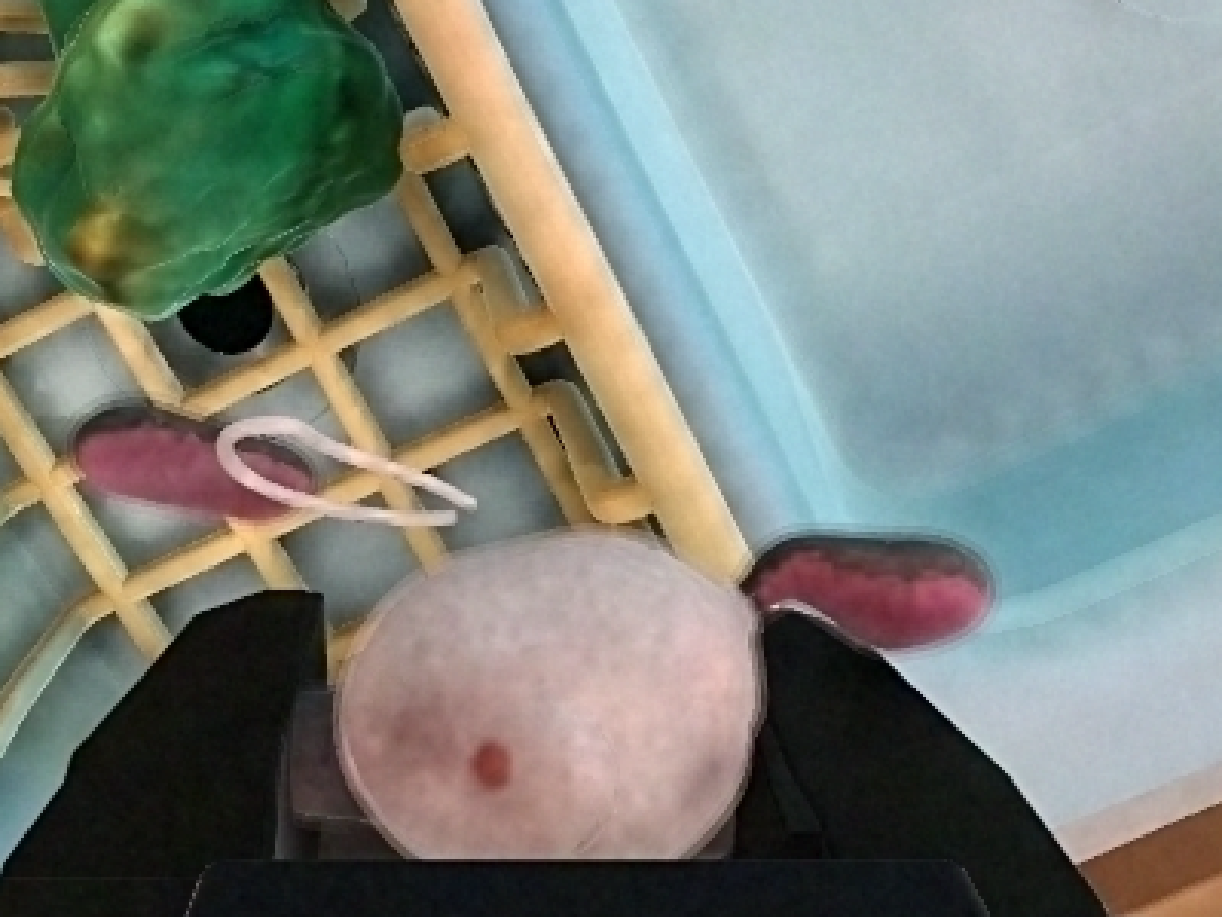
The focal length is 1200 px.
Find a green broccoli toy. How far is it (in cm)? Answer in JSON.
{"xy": [169, 132], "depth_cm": 12.9}
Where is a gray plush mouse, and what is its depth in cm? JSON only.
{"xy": [609, 649], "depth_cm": 8.6}
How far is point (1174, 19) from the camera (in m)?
0.192
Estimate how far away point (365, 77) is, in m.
0.140
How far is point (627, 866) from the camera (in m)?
0.042
